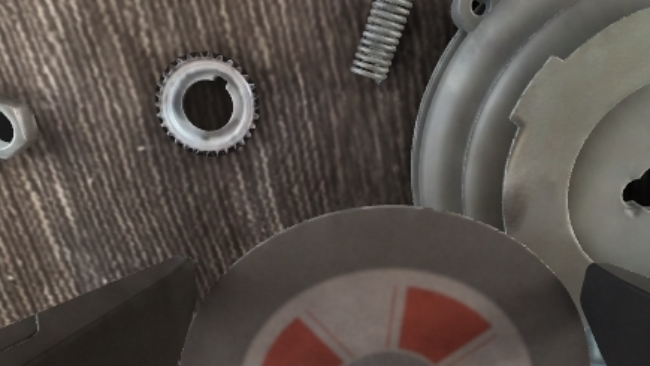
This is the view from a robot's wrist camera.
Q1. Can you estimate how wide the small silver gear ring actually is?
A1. 3.4 cm.

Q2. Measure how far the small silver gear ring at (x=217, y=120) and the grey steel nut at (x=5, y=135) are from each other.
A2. 7.4 cm.

